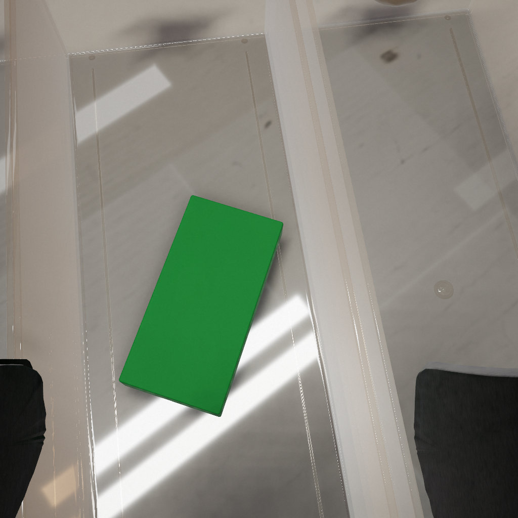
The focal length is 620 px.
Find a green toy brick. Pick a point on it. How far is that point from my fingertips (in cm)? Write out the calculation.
Where the fingertips would meet: pixel (215, 357), depth ≈ 9.4 cm
Green toy brick: pixel (204, 320), depth ≈ 19.1 cm
Forward = object depth − fingertip depth = 19.1 − 9.4 = 9.7 cm
Right of the fingertips ≈ -1.0 cm
Down from the fingertips ≈ 0.4 cm
Distance = √(forward² + right² + down²) = √(9.7² + (-1.0)² + 0.4²) = 9.8 cm
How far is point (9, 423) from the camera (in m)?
0.09
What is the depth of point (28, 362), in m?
0.10
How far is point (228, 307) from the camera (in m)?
0.19
